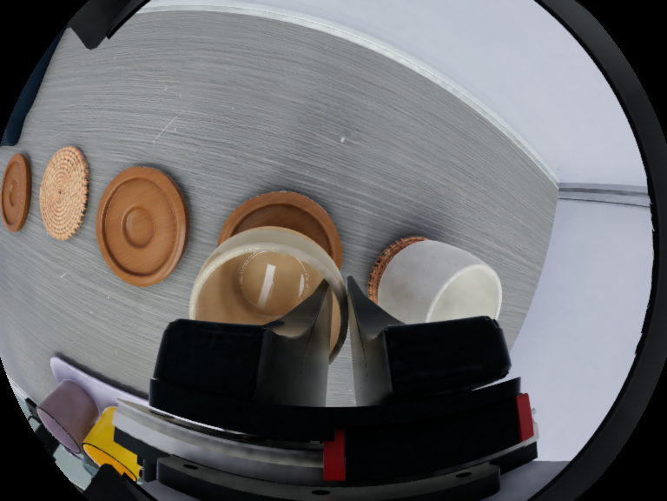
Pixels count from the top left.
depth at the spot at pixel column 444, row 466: 2.0 cm
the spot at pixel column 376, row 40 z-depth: 19.9 cm
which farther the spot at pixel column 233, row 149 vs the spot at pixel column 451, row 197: the spot at pixel column 451, row 197
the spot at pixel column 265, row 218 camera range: 19.4 cm
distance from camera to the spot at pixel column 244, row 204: 18.4 cm
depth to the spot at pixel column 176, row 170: 17.6 cm
